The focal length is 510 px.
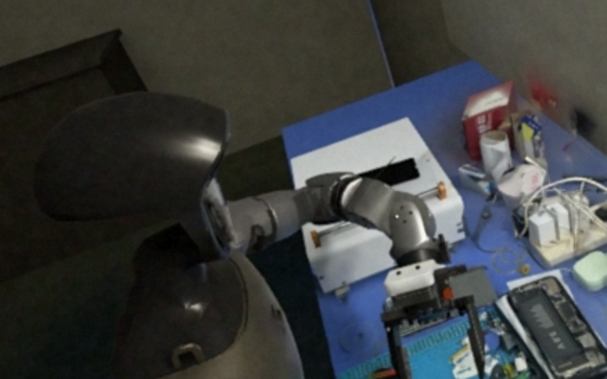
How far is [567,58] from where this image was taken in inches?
35.49

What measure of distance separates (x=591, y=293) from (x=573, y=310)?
0.280 ft

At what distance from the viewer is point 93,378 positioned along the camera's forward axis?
2.126m

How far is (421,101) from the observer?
1337mm

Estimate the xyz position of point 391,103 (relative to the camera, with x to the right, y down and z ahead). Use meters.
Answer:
(0.258, -0.245, 1.391)

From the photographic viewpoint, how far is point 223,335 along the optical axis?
45.4 centimetres

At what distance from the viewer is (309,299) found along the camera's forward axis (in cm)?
200.5

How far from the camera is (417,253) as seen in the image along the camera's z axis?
55.4 cm

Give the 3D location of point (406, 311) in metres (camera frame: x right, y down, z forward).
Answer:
(0.117, 0.128, 0.552)

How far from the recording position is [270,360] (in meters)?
0.462

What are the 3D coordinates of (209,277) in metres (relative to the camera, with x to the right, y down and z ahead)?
(-0.074, 0.075, 0.497)

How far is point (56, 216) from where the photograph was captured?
0.392m

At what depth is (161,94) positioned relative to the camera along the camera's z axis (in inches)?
16.29
